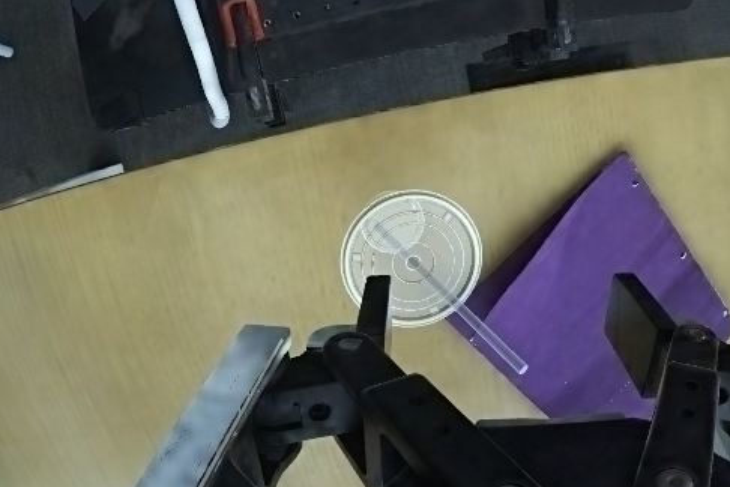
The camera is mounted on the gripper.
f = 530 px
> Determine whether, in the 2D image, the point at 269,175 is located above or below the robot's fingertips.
above
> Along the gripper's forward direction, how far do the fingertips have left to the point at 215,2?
29.6 centimetres
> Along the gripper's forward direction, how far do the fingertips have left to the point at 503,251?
31.5 centimetres
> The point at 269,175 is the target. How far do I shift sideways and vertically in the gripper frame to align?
15.7 centimetres to the left and 3.2 centimetres down
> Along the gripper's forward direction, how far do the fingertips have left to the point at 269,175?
28.7 centimetres
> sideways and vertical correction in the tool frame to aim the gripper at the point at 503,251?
5.3 centimetres to the right and 11.3 centimetres down
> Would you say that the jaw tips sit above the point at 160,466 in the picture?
yes
